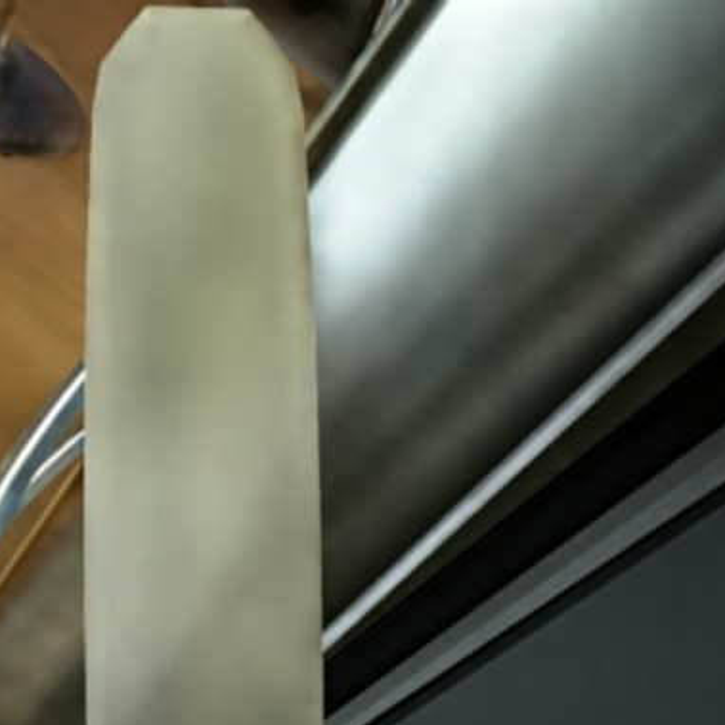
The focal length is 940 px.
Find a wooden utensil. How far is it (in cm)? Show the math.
Pixel: (167, 538)
Edges: (84, 461), (318, 461)
Size in the image = 318 - 84 = 234 px
Actual size ≈ 1.9 cm
Depth = focal length * actual size / size in the image = 940 * 1.9 / 234 = 7.6 cm
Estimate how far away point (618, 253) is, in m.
0.19
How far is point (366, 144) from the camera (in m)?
0.20
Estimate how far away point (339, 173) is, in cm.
20.1
